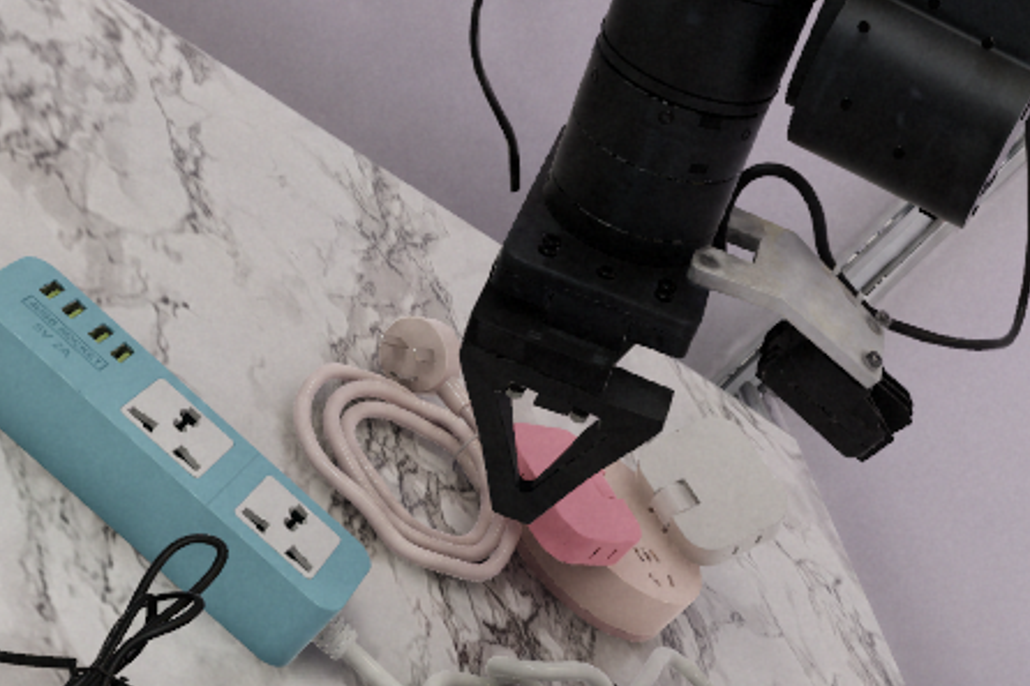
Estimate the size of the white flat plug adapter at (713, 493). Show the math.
Physical size ≈ 6.7 cm
Endpoints: (672, 432), (750, 549)
Size in pixels = √((750 − 672)² + (549 − 432)²) = 141 px
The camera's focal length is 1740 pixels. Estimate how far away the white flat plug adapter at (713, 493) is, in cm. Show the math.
Distance from the camera = focal length × physical size / size in pixels = 1740 × 6.7 / 141 = 82.7 cm
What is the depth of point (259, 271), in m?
0.778
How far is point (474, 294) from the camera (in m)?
0.934
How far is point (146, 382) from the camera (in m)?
0.590
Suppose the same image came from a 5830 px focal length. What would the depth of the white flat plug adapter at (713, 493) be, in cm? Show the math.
Distance from the camera = focal length × physical size / size in pixels = 5830 × 6.7 / 141 = 277.0 cm
